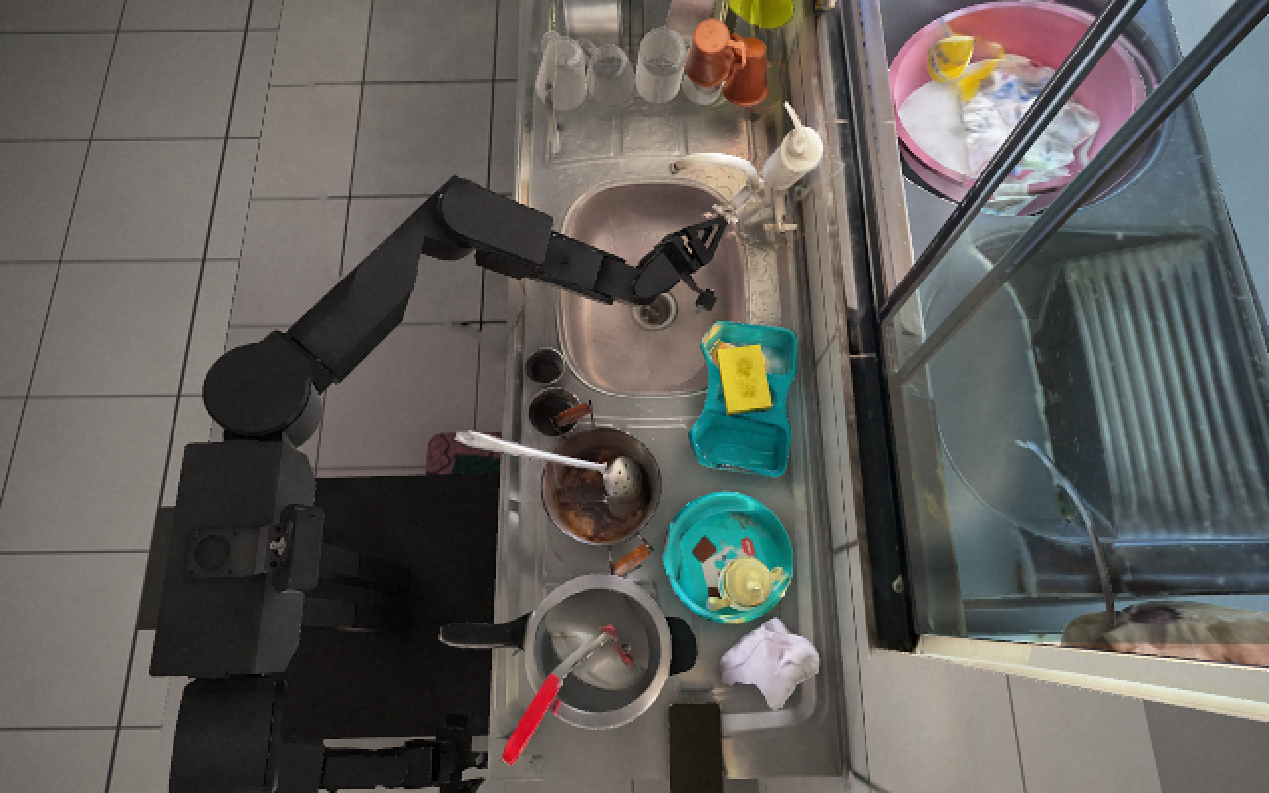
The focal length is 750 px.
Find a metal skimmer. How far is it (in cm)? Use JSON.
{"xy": [623, 484], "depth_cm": 117.8}
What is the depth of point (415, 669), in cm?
174.5
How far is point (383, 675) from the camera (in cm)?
174.1
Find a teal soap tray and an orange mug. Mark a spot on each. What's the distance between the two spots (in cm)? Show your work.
Teal soap tray: pixel (738, 435), depth ≈ 123.1 cm
Orange mug: pixel (752, 82), depth ≈ 128.8 cm
Gap in the image plane ≈ 60.3 cm
Depth gap = 128.8 - 123.1 = 5.7 cm
Distance = sqrt(gap in the image plane^2 + depth gap^2) = sqrt(60.3^2 + 5.7^2) = 60.6 cm
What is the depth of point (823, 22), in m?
1.270
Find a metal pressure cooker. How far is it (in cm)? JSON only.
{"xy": [667, 649], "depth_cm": 97.7}
